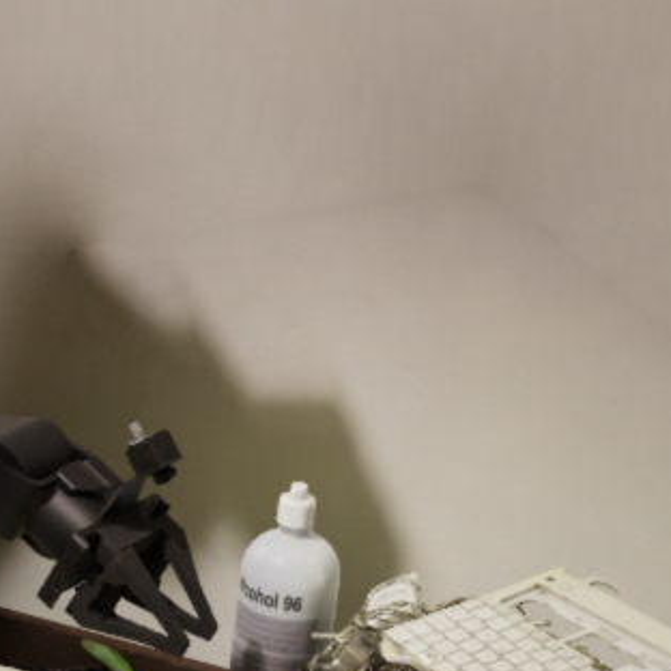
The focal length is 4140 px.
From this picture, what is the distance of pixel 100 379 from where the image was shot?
3.176 meters

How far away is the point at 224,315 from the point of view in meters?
3.136

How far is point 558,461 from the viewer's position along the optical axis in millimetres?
3108

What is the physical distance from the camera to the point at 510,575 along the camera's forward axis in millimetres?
3144

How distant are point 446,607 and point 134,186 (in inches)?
16.25

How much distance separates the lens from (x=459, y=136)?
3.052m

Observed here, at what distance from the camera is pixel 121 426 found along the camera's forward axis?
3183 millimetres

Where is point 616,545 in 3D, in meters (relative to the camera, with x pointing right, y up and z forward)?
(0.211, -0.158, 3.117)

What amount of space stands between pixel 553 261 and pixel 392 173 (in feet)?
0.447

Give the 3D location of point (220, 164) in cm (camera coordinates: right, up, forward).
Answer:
(-8.6, 12.8, 310.2)

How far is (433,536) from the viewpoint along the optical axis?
3150mm

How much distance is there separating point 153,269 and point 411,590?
35.1 cm

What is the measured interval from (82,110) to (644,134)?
16.79 inches

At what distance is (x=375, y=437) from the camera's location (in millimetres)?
3137

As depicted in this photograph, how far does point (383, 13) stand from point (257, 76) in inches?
4.32

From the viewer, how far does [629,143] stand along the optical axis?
302.3 centimetres

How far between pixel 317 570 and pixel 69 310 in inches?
12.62

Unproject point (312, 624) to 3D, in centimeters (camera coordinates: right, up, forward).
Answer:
(-1.6, -21.0, 299.9)
